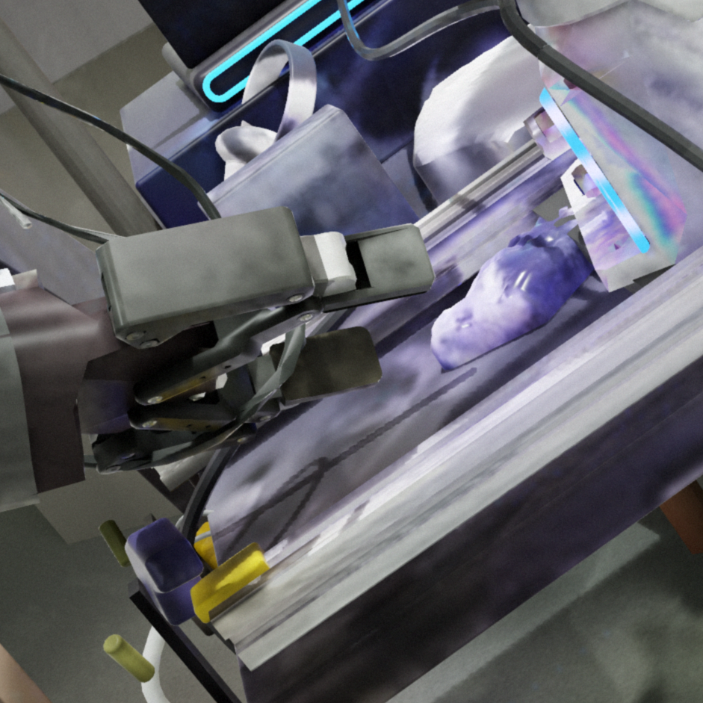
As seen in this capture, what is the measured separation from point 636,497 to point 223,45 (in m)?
0.647

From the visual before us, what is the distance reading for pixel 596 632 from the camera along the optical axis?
2.278 meters

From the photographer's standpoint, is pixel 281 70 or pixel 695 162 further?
pixel 281 70

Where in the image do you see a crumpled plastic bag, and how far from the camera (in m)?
[553, 260], 0.747 m

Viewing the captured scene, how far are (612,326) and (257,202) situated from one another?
1.229 feet

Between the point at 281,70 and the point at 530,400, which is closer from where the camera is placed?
the point at 530,400

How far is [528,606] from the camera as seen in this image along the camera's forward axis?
8.014 feet

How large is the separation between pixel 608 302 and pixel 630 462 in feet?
0.432

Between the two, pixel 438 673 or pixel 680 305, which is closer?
pixel 680 305

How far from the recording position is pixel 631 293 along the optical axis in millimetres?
710

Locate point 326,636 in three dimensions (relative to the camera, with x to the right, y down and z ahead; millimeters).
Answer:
(-9, 105, 622)

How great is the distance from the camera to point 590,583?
2.390 meters

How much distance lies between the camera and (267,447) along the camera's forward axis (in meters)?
0.826

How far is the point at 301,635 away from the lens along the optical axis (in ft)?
1.984

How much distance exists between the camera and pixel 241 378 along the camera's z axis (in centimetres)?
59.0

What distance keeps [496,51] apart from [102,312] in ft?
1.953

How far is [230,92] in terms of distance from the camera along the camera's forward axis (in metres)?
1.132

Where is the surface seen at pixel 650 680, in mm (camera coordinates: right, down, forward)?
(375, 414, 2113)
